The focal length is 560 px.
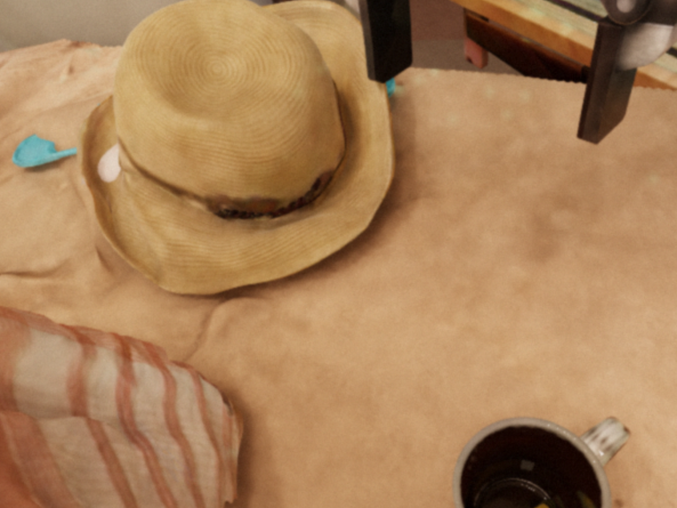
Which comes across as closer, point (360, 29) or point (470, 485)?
point (470, 485)

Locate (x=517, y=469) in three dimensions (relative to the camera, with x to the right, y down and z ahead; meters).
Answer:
(0.111, 0.133, 0.328)

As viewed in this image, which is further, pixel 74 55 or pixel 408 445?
pixel 74 55

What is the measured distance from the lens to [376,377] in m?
0.410

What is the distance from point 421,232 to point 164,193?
227 millimetres

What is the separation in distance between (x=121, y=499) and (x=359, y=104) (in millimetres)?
412

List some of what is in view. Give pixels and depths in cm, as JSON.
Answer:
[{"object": "straw hat", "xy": [193, 200], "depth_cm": 49.8}, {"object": "blue hanger", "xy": [42, 153], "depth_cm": 62.9}]

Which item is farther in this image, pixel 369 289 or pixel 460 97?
pixel 460 97

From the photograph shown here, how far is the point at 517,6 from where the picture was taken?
0.687 metres

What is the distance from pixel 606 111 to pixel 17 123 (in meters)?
0.707

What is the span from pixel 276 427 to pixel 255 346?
2.86 inches

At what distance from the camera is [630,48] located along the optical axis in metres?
0.167

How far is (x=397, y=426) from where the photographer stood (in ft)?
1.264

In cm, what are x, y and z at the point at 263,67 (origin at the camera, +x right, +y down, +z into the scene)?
(-5.8, -14.3, 46.3)

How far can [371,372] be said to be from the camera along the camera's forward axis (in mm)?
413

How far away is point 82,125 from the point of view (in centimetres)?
56.8

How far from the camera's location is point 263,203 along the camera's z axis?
485 mm

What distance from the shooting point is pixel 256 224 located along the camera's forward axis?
0.507m
